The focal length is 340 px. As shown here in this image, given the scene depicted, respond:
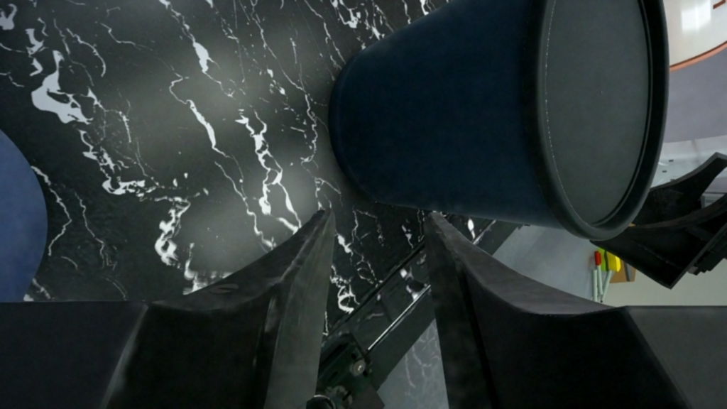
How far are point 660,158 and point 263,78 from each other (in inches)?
22.79

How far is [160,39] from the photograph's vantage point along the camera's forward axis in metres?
0.311

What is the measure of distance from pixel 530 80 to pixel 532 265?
0.616 meters

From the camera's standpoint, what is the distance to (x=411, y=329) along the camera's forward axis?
525 millimetres

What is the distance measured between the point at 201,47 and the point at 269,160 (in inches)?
4.97

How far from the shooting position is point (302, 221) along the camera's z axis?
16.00 inches

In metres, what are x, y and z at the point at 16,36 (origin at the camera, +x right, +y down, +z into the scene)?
(-0.266, -0.129, 0.259)

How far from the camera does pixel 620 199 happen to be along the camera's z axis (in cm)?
30.9

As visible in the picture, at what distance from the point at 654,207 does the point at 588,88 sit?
9.88 inches

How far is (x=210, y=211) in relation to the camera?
0.347 m

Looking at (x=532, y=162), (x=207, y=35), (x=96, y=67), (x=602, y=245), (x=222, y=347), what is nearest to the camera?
(x=222, y=347)

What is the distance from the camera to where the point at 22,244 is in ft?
0.512

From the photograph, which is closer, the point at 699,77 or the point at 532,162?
the point at 532,162

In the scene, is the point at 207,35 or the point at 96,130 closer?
the point at 96,130

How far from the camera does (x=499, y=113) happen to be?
0.223 metres

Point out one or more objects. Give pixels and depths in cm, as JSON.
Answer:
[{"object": "dark blue bucket", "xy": [505, 78], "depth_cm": 21.5}]

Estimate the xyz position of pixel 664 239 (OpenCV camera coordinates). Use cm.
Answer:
(29.6, 3.5, 33.3)

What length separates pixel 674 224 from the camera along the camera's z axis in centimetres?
31.5
